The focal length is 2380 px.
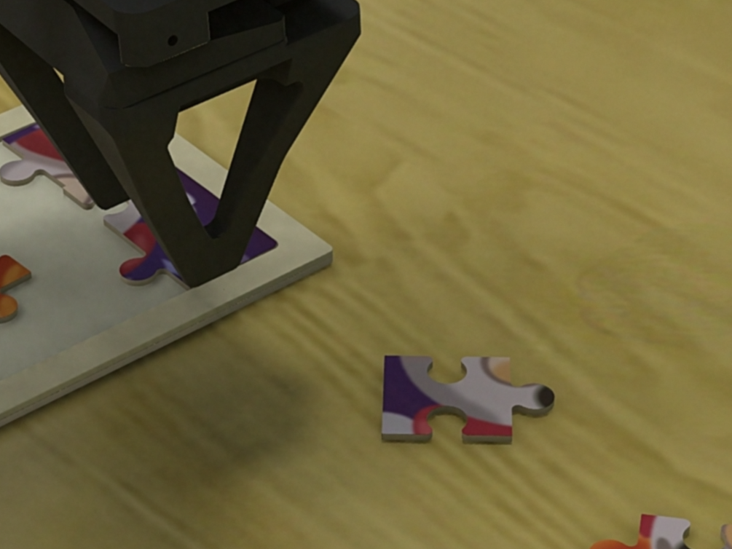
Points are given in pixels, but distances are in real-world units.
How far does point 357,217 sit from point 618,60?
11.1 centimetres

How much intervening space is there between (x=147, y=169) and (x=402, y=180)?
146 mm

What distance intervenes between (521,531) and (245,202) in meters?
0.10

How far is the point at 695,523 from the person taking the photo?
54.6 centimetres

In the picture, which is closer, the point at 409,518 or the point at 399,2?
the point at 409,518

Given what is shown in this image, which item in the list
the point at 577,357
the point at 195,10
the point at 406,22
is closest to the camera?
the point at 195,10

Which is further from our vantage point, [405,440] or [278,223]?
[278,223]

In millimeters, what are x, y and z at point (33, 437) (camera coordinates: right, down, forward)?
(-80, 39, 571)

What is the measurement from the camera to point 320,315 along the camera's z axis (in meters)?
0.61

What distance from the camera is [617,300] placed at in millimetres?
613

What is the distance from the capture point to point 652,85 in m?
0.69

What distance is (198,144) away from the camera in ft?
2.20

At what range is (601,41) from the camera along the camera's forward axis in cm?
71.4

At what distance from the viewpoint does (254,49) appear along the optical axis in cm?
51.5

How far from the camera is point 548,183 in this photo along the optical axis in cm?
65.5

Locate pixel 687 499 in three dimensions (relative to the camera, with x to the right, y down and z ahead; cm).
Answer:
(7.5, 5.2, 55.3)

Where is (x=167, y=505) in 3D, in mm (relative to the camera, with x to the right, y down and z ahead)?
(-46, 54, 552)

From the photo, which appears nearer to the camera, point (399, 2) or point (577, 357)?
point (577, 357)

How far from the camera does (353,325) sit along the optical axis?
60.5 centimetres

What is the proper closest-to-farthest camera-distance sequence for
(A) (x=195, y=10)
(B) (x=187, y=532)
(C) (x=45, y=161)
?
1. (A) (x=195, y=10)
2. (B) (x=187, y=532)
3. (C) (x=45, y=161)

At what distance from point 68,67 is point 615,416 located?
16.2 centimetres

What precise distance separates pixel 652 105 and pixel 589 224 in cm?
6.2

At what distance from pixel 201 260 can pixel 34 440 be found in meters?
0.06
